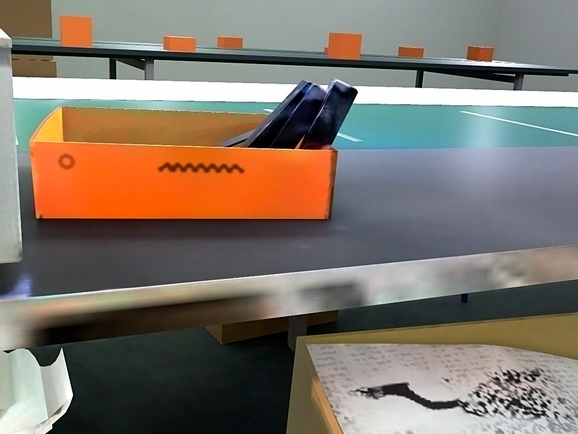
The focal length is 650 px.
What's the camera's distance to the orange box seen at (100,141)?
About 60.8 cm
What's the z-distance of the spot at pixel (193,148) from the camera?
About 44.7 cm
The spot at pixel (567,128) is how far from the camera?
About 113.3 cm
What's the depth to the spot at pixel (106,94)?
About 122.4 cm
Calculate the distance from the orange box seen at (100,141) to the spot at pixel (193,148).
About 19.8 cm
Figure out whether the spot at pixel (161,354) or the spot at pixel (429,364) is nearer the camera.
The spot at pixel (429,364)
